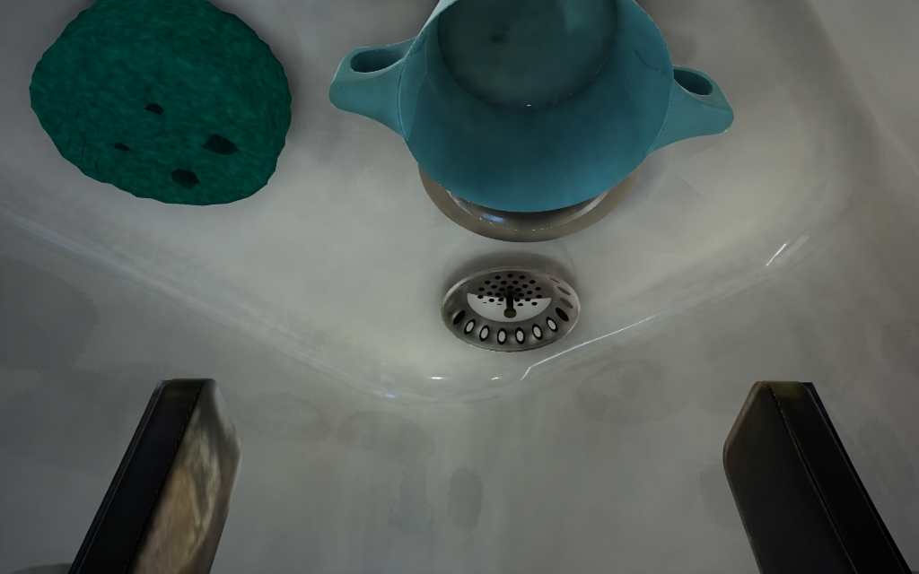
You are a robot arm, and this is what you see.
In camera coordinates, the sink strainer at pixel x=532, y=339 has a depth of forty-two centimetres.
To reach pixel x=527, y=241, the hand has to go right.
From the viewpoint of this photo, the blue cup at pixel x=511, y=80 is twenty-seven centimetres away.
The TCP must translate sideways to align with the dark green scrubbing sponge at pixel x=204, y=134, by eleven centimetres to the left.
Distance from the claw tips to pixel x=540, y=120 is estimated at nineteen centimetres.
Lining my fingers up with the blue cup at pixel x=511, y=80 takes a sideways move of two centimetres to the right.
